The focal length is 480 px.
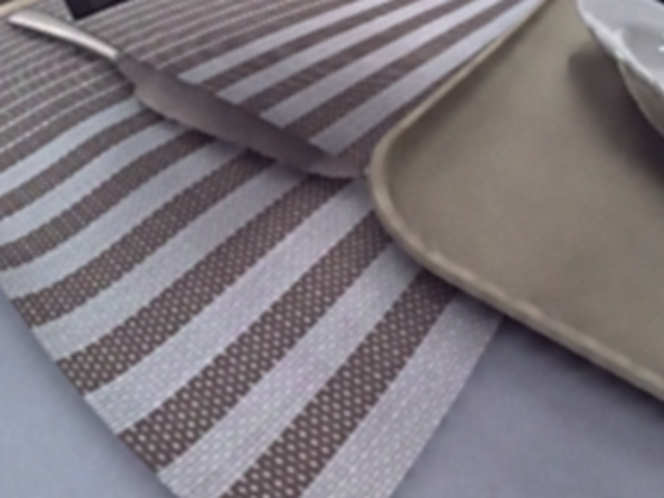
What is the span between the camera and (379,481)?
9.0 cm

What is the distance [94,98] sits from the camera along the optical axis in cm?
16.3

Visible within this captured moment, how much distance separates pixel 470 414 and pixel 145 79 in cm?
15.8

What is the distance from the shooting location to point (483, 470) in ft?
0.313

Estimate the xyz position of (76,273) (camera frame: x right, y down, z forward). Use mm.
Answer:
(-66, 7, 113)

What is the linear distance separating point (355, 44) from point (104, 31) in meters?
0.125

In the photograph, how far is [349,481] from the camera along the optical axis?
3.53 inches

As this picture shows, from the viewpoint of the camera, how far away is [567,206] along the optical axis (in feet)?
0.487

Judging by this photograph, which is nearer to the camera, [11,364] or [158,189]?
[11,364]

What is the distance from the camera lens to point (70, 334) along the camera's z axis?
0.099 m

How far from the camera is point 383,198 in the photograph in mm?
122

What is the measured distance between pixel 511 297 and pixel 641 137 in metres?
0.148

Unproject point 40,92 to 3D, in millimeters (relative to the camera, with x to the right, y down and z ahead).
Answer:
(-119, -61, 163)

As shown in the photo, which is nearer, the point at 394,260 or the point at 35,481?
the point at 35,481

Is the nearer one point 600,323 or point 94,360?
point 94,360

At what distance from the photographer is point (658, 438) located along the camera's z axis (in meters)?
0.101

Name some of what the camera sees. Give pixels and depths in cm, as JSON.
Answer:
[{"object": "silver table knife", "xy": [228, 124], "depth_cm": 15.2}]

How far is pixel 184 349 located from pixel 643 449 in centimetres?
11.6
